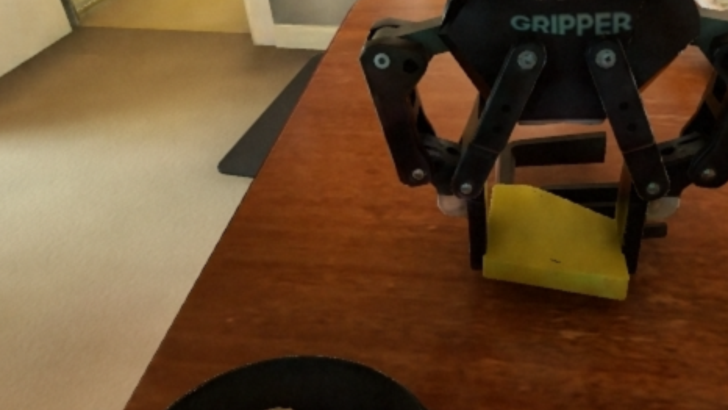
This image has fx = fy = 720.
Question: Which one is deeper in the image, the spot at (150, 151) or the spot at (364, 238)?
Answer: spot at (150, 151)

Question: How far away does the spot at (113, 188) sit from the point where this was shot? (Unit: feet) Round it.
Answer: 6

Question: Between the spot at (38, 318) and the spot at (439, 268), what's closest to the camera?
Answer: spot at (439, 268)

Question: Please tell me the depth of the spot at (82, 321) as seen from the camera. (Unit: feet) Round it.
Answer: 5

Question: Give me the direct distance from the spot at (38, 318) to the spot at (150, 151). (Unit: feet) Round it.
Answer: 2

